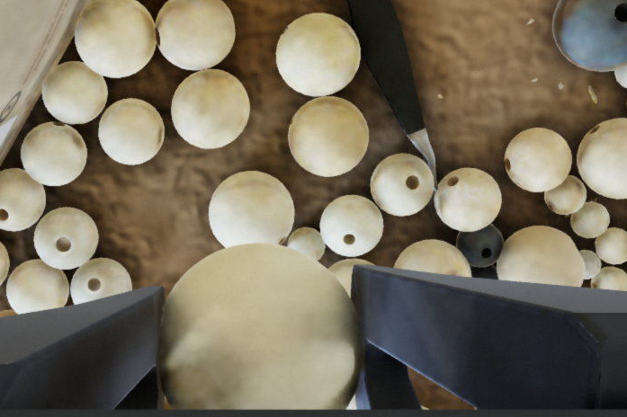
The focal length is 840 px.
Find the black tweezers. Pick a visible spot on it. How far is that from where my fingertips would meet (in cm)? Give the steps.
Where the fingertips would meet: pixel (257, 316), depth ≈ 12.9 cm
Black tweezers: pixel (388, 73), depth ≈ 25.2 cm
Ahead = object depth - fingertip depth = 25.2 - 12.9 = 12.3 cm
Right of the fingertips ≈ 4.3 cm
Down from the fingertips ≈ -5.3 cm
Straight-line distance = √(ahead² + right² + down²) = √(12.3² + 4.3² + (-5.3)²) = 14.1 cm
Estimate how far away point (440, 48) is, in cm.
25.9
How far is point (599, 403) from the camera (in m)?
0.050
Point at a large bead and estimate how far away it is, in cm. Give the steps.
Location: (195, 37)
Opposite edges: (154, 30), (234, 30)
Size in the image = 234 - 154 = 80 px
Physical size ≈ 2.4 cm
Depth = focal length × physical size / size in the image = 840 × 2.4 / 80 = 25.2 cm
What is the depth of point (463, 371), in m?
0.073
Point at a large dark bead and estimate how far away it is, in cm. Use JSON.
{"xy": [603, 8], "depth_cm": 22.9}
